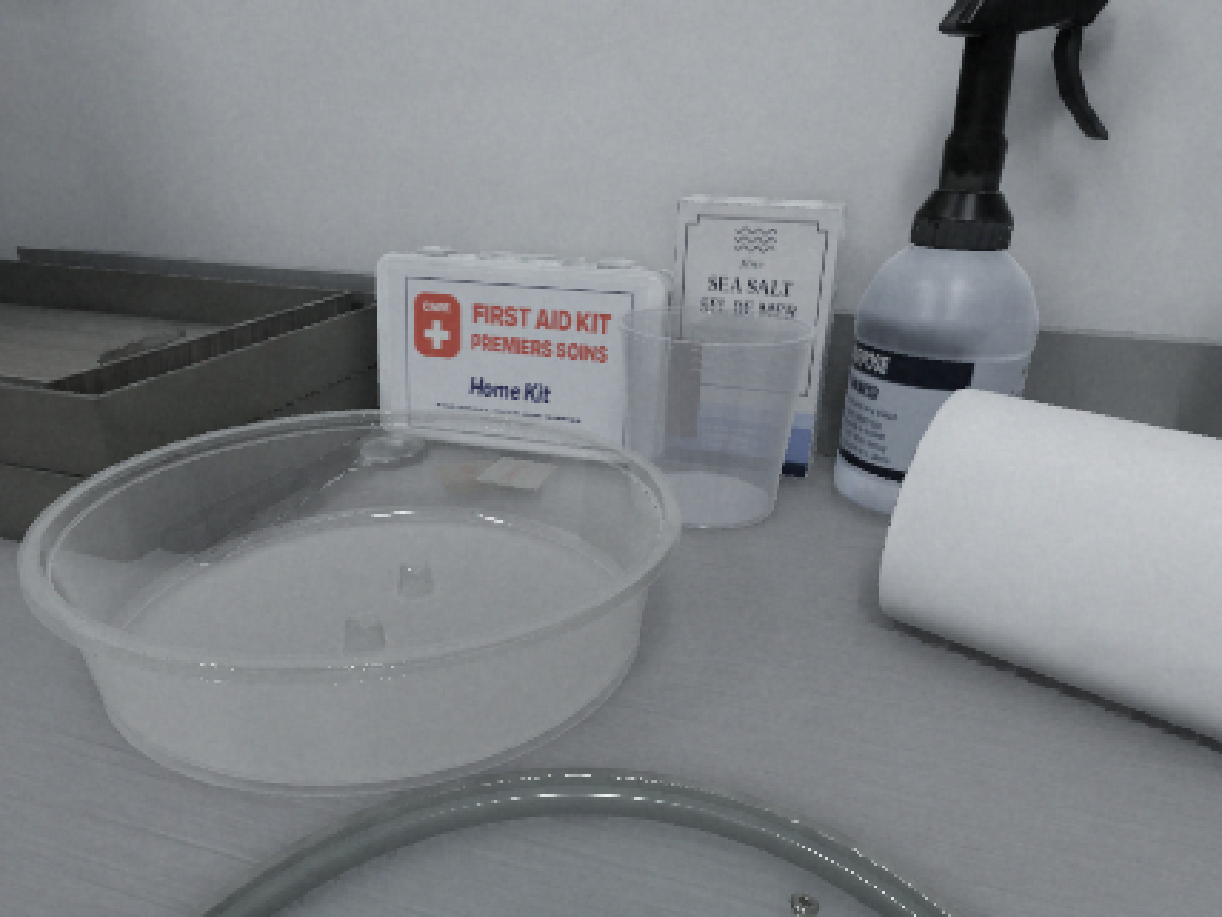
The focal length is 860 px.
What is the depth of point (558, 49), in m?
0.586
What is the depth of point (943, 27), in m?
0.446
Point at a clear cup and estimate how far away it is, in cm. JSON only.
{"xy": [712, 369], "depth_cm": 44.9}
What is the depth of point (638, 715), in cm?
33.5
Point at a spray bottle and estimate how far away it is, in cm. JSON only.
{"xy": [932, 295], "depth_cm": 46.7}
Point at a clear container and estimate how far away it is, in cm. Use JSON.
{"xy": [249, 598], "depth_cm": 40.3}
